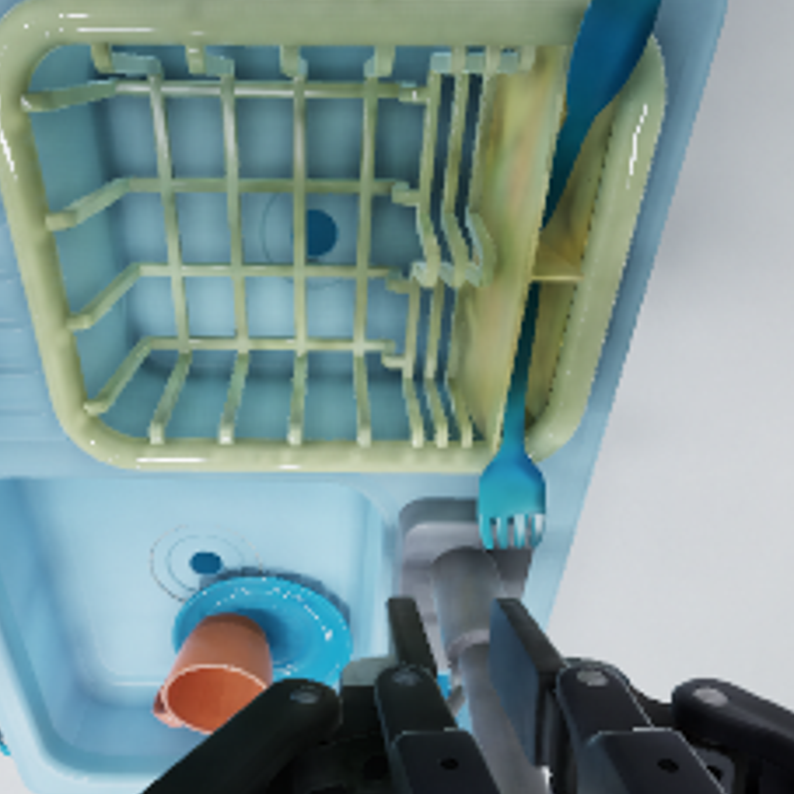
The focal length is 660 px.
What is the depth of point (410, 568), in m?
0.25
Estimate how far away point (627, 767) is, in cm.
9.0
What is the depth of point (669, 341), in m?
0.32
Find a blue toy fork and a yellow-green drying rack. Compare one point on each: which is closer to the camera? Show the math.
Blue toy fork: pixel (522, 480), depth ~ 22.8 cm
Yellow-green drying rack: pixel (533, 29), depth ~ 16.3 cm
Comparison: 16.3 < 22.8
Answer: yellow-green drying rack
